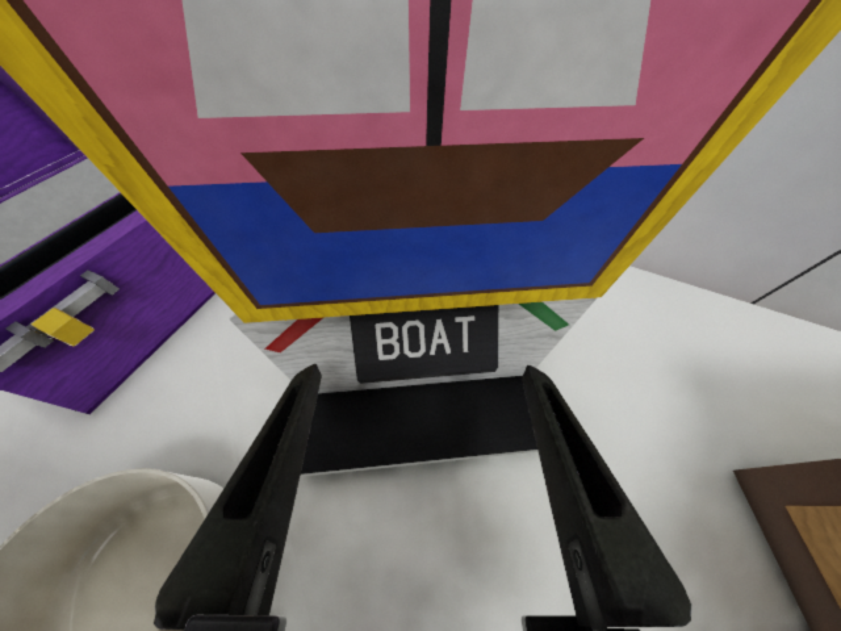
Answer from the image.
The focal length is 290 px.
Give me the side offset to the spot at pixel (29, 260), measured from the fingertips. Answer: 27.0 cm left
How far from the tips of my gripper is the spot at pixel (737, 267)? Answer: around 35.5 cm
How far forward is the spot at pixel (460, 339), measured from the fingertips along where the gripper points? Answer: around 1.8 cm
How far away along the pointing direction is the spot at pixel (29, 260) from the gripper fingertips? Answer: around 10.2 cm
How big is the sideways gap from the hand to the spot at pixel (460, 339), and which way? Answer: 1.7 cm right
